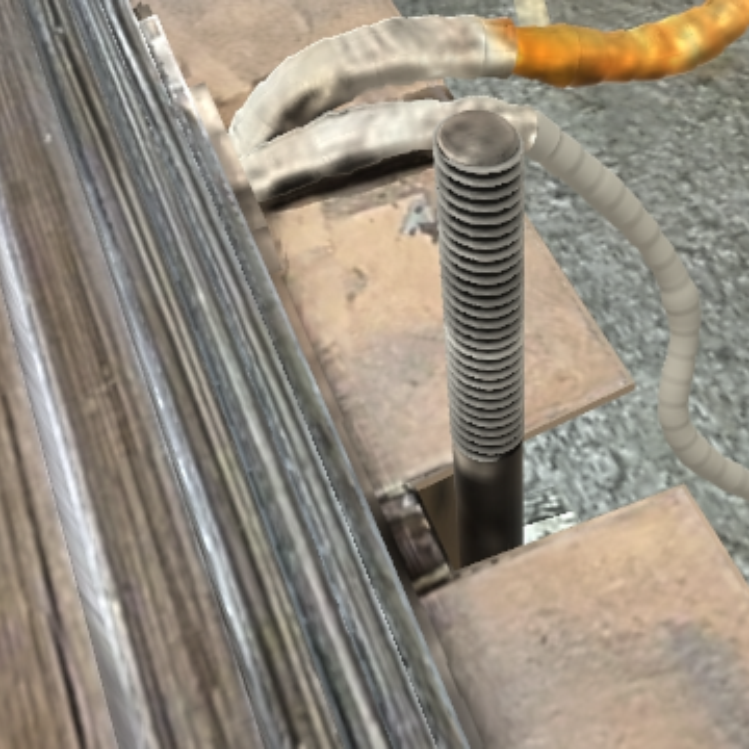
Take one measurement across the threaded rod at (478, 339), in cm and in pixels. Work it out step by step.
Actual size ≈ 1.2 cm
Endpoints: (443, 339), (523, 339)
Size in the image = 523 - 443 = 80 px
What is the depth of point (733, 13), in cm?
32.9
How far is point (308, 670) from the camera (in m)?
0.165
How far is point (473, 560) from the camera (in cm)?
26.1
